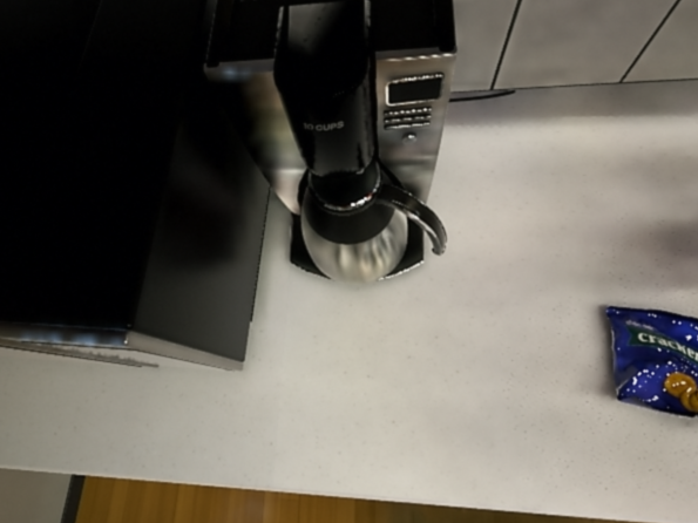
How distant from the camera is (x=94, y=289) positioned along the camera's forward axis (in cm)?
33.8

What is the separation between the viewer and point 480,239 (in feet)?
2.171

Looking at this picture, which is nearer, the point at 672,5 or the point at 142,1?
the point at 142,1

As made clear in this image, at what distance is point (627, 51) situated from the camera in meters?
0.652

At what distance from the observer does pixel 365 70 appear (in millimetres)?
335

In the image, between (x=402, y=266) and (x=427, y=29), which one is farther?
(x=402, y=266)

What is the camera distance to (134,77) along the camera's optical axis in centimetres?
39.9

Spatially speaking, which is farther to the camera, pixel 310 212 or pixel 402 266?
pixel 402 266

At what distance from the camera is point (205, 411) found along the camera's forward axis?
24.43 inches

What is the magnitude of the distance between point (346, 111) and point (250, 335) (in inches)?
16.05

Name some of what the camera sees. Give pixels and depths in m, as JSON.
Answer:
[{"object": "steel coffee carafe", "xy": [378, 244], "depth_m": 0.541}, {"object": "microwave", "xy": [0, 218], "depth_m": 0.366}, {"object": "black coffee maker", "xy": [309, 54], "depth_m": 0.344}]

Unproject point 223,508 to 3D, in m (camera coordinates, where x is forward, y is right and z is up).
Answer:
(1.374, -0.400, -0.768)

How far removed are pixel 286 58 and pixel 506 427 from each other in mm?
517

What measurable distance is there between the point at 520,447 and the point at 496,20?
0.576m

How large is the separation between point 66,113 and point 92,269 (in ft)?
0.562

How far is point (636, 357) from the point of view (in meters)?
0.573

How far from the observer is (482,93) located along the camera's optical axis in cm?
74.0

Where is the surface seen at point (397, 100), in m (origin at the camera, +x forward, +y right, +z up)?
(0.374, 0.041, 0.144)
